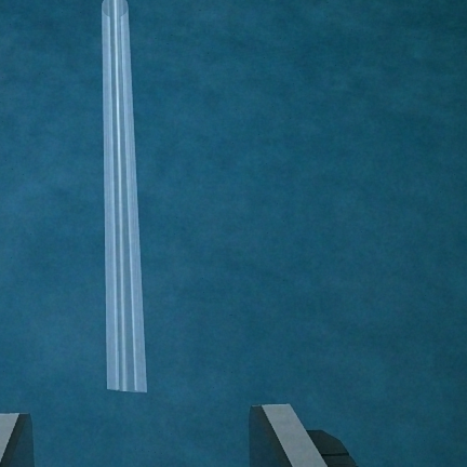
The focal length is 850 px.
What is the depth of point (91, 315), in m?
0.255
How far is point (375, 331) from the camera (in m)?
0.250
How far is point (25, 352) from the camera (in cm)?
24.7
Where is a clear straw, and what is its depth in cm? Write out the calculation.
Position in the image: (116, 211)
Edge pixels: (103, 196), (137, 195)
Apparent size = sqrt((137 - 103)**2 + (196 - 195)**2) = 34 px
Actual size ~ 1.1 cm
Distance = focal length * actual size / apparent size = 850 * 1.1 / 34 = 27.5 cm
